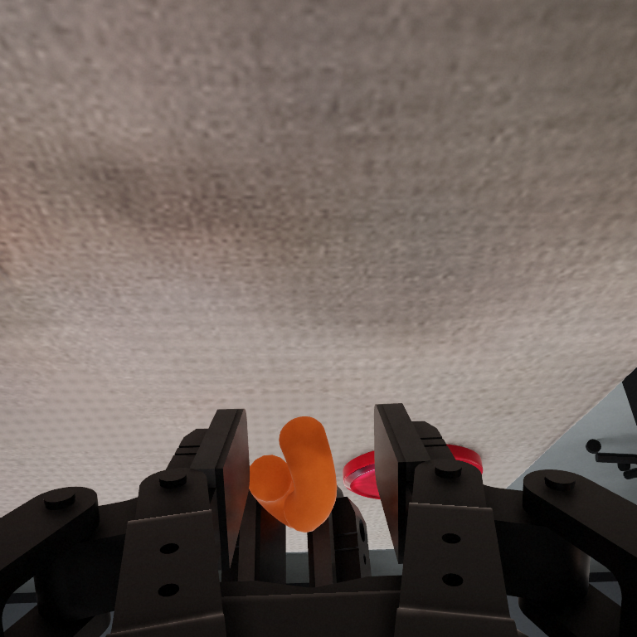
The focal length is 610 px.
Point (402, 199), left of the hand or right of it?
Right, no doubt.

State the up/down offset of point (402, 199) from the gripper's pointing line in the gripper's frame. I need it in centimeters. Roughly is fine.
Jog 6cm up.

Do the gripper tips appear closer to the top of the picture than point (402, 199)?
No.

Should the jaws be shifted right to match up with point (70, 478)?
No.

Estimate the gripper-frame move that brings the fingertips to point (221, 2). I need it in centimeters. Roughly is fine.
2cm to the left, 11cm up and 1cm forward, relative to the hand.

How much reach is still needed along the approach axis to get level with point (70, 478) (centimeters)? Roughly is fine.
Approx. 26cm.

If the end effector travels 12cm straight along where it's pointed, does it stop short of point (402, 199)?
No.

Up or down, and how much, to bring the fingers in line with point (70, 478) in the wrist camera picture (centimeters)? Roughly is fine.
Just 14cm down.

